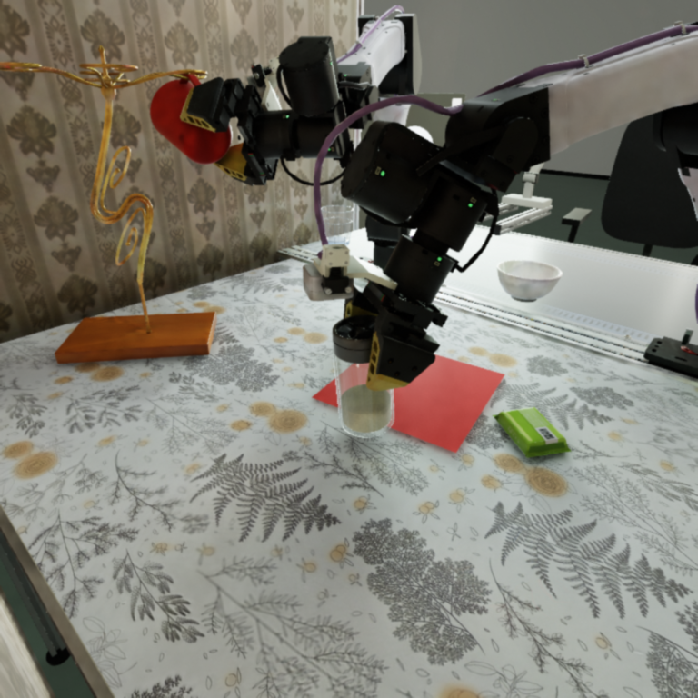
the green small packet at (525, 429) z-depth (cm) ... 52.1
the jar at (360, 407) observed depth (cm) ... 47.4
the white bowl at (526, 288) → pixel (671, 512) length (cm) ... 48.5
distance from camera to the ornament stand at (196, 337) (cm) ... 70.7
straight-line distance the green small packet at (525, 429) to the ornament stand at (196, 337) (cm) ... 48.3
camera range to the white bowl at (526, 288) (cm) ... 84.7
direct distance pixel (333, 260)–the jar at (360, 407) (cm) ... 16.1
